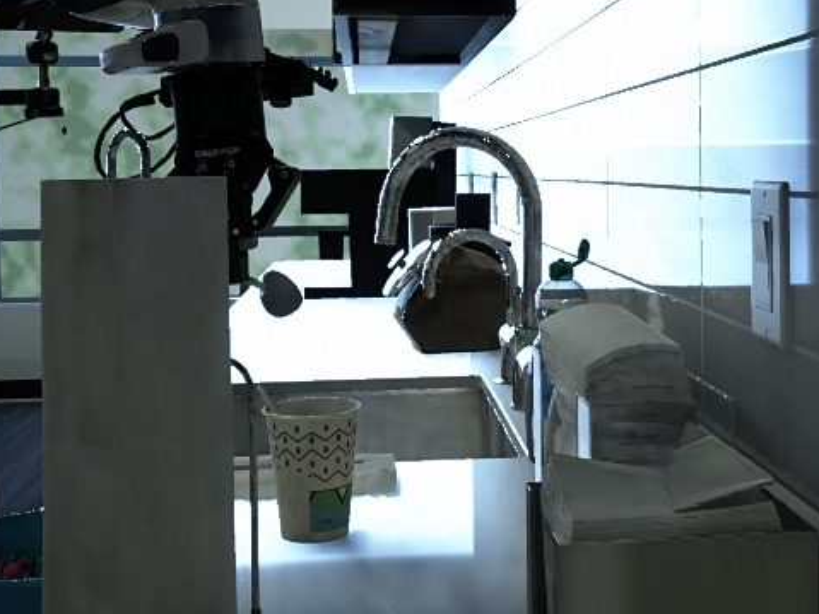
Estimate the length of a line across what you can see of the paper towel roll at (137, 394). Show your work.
Physical size ≈ 10.4 cm
Opposite edges: (42, 396), (232, 394)
Size in pixels = √((232 − 42)² + (396 − 394)²) = 190 px
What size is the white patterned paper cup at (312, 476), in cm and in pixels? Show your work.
Physical size ≈ 13.6 cm
Opposite edges: (312, 397), (312, 543)
Size in pixels = 543 − 397 = 146 px
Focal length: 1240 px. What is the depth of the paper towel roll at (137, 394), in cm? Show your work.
Distance from the camera = focal length × physical size / size in pixels = 1240 × 10.4 / 190 = 67.9 cm
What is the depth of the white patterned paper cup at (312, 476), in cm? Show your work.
Distance from the camera = focal length × physical size / size in pixels = 1240 × 13.6 / 146 = 115.5 cm
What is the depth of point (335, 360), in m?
2.125
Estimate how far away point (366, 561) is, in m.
1.031
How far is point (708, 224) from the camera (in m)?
1.033
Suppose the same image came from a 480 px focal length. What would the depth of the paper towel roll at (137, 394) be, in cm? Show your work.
Distance from the camera = focal length × physical size / size in pixels = 480 × 10.4 / 190 = 26.3 cm
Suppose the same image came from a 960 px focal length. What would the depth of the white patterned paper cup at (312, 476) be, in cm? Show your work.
Distance from the camera = focal length × physical size / size in pixels = 960 × 13.6 / 146 = 89.4 cm
